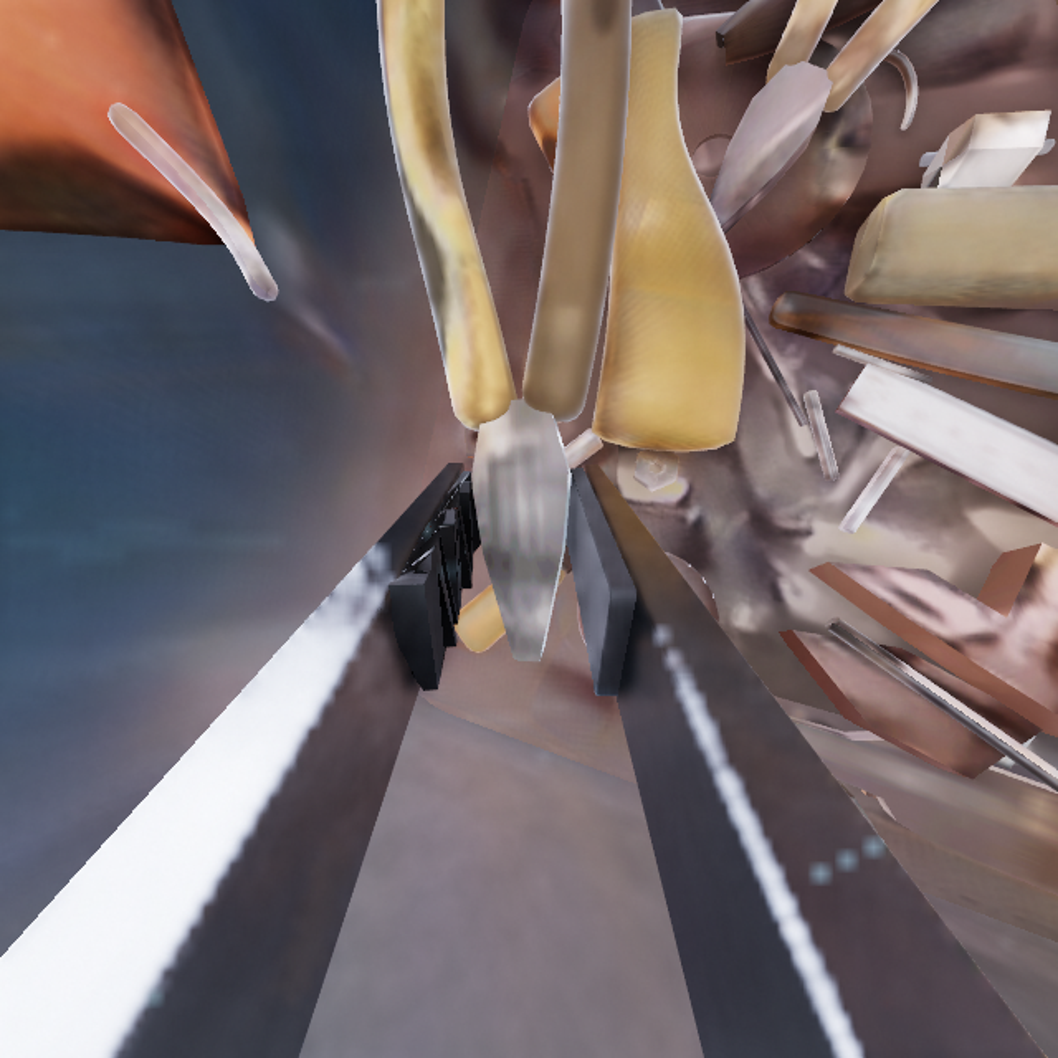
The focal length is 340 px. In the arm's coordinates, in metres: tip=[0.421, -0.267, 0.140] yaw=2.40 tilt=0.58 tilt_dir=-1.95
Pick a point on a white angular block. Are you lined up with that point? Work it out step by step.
White angular block: at (1019, 136)
Going straight down, the gripper lands at: (555, 519)
Gap right in the image ≈ 0.130 m
Gap up in the image ≈ 0.101 m
Image right, in the arm's axes = (cos(yaw), sin(yaw)) = (cos(2.40), sin(2.40)) = (-0.737, 0.675)
Image up, in the arm's axes = (-sin(yaw), cos(yaw)) = (-0.675, -0.737)
Move = gap right * image right + gap up * image up = 0.130 * (-0.737, 0.675) + 0.101 * (-0.675, -0.737) = (-0.164, 0.013) m
Goal = tip + move = (0.421, -0.267) + (-0.164, 0.013) = (0.257, -0.254) m
Distance to move = sqrt((-0.164)^2 + 0.013^2) = 0.165 m
Lined up (within 0.02 m)? 0.165 >= 0.02, so no
